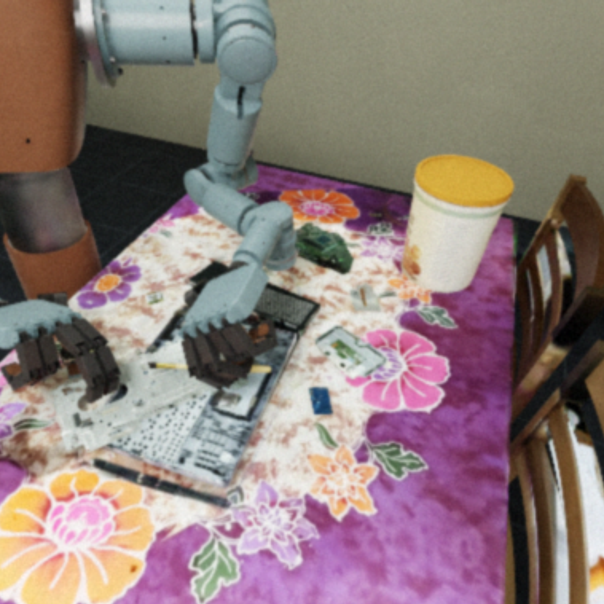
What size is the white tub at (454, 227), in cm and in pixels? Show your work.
Actual size ≈ 27.1 cm
Edge pixels: (436, 291), (470, 158)
Size in pixels = √((470 - 436)² + (291 - 158)²) = 137 px
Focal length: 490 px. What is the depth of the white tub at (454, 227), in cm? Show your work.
Depth = focal length · actual size / size in pixels = 490 · 27.1 / 137 = 96.9 cm
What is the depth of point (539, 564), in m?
0.65
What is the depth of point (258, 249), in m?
0.74
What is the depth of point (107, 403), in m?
0.73
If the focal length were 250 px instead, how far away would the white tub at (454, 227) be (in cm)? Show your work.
Depth = focal length · actual size / size in pixels = 250 · 27.1 / 137 = 49.5 cm
